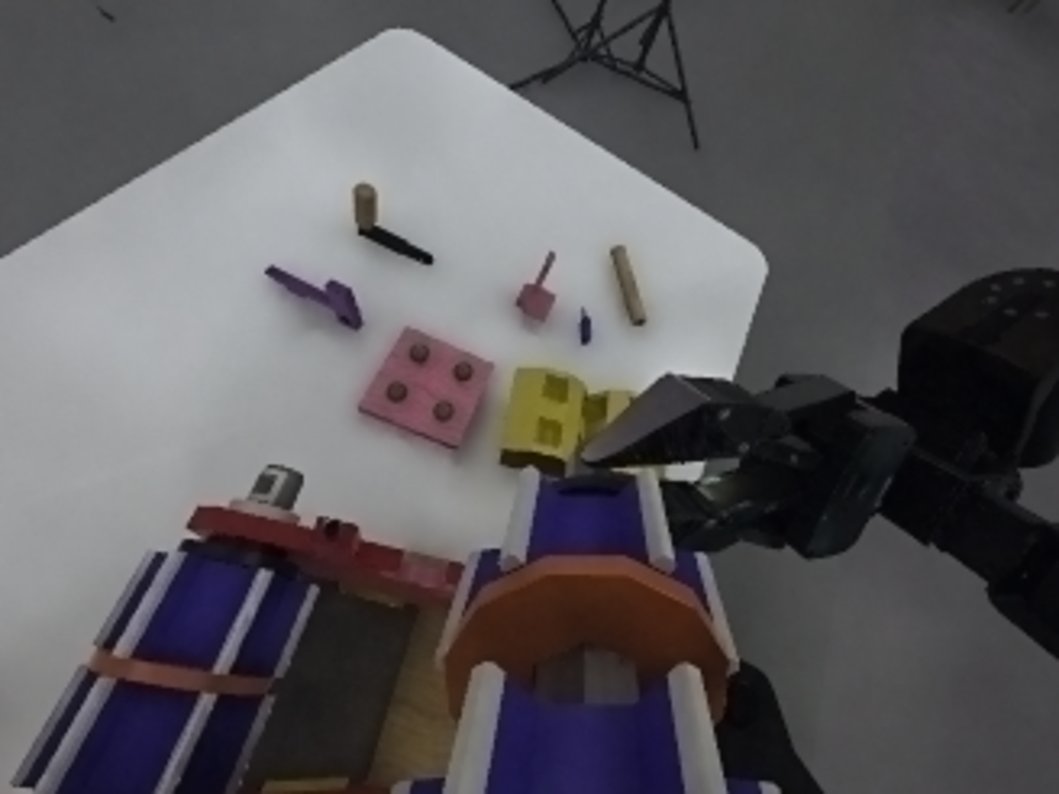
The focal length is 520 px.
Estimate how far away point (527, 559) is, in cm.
11.6
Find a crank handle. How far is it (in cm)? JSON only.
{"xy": [369, 198], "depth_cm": 47.6}
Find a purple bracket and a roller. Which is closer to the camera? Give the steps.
Purple bracket: at (343, 295), depth ≈ 42.7 cm
Roller: at (159, 660), depth ≈ 19.6 cm
Comparison: 19.6 < 42.7
Answer: roller
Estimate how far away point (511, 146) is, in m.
0.656
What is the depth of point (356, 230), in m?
0.523
